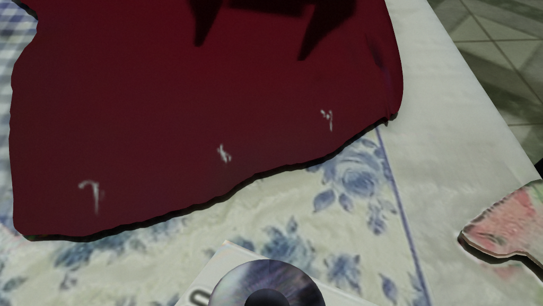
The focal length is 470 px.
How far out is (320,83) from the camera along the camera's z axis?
230 millimetres

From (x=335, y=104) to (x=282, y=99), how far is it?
2.5cm

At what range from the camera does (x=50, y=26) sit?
0.874 ft

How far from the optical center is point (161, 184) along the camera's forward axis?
185 mm

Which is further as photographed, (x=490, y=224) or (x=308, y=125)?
(x=308, y=125)

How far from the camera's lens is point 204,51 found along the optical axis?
0.799 ft

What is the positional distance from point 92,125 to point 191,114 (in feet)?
0.139

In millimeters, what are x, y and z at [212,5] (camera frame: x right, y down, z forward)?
(-34, -86, 274)

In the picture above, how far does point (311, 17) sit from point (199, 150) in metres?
0.118

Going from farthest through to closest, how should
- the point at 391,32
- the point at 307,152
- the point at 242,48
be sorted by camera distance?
1. the point at 391,32
2. the point at 242,48
3. the point at 307,152

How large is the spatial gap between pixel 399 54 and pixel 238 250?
0.147 m

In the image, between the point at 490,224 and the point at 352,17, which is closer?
the point at 490,224

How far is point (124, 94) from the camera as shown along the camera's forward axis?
216 millimetres

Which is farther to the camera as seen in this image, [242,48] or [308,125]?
[242,48]

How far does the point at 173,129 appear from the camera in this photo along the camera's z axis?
0.663ft

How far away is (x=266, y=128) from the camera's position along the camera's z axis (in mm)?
207

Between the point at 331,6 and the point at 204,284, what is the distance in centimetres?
18.5

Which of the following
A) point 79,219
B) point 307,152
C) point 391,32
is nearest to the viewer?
point 79,219

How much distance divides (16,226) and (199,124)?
0.266ft

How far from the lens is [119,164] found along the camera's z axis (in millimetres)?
188

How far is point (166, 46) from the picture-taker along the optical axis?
0.243m

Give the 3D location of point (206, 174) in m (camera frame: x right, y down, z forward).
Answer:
(-0.026, 0.009, 0.190)

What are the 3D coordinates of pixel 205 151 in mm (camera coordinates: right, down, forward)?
(-27, -1, 195)
